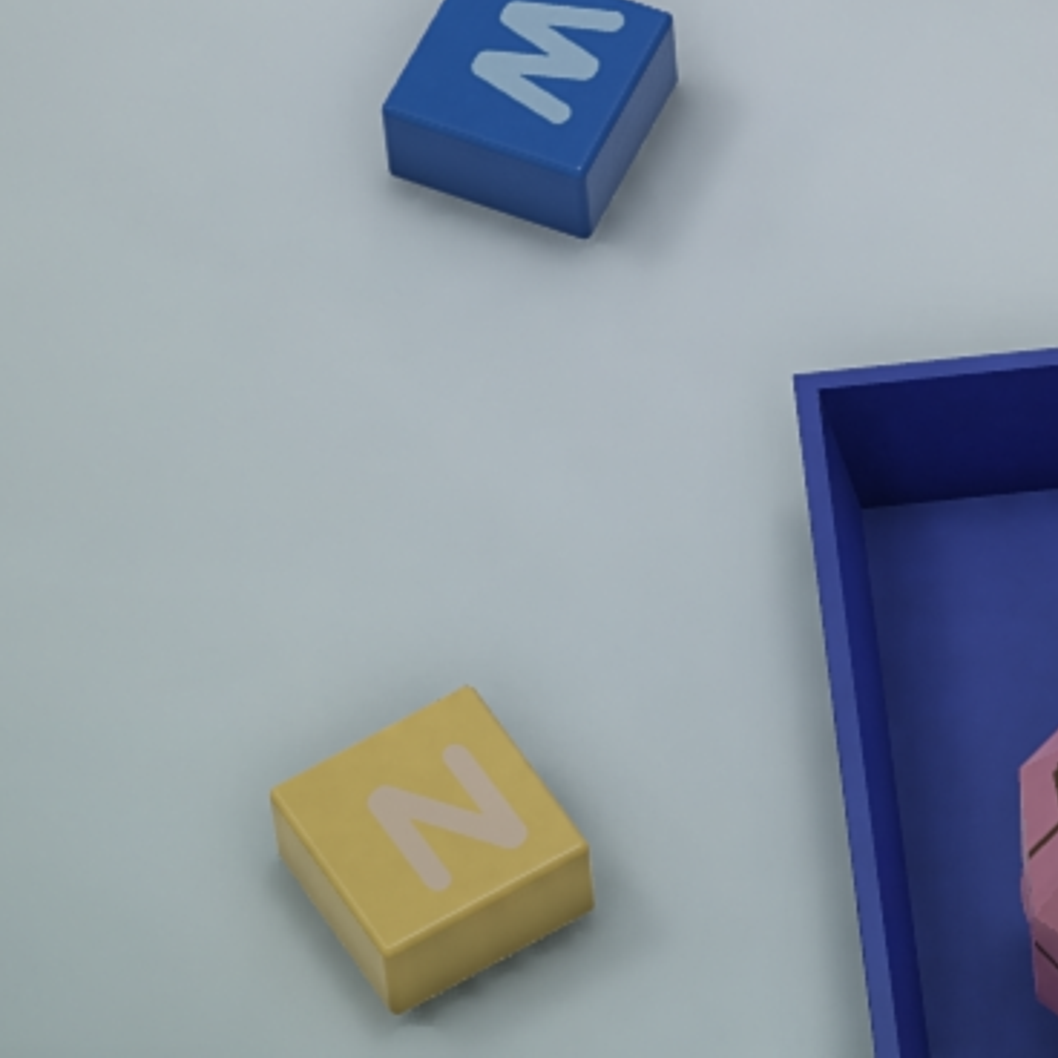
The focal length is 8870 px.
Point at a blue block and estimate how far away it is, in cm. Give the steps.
Position in the image: (536, 81)
Opposite edges: (411, 54), (649, 133)
Size in pixels = sqrt((649 - 411)^2 + (133 - 54)^2) = 251 px
True size ≈ 3.3 cm
Distance = focal length * true size / size in pixels = 8870 * 3.3 / 251 = 116.6 cm
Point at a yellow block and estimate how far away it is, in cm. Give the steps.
Position in the image: (432, 843)
Opposite edges: (372, 736), (495, 963)
Size in pixels = sqrt((495 - 372)^2 + (963 - 736)^2) = 258 px
True size ≈ 3.2 cm
Distance = focal length * true size / size in pixels = 8870 * 3.2 / 258 = 110.0 cm
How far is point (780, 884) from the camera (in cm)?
111.0
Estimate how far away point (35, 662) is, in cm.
113.2
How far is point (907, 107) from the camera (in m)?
1.18
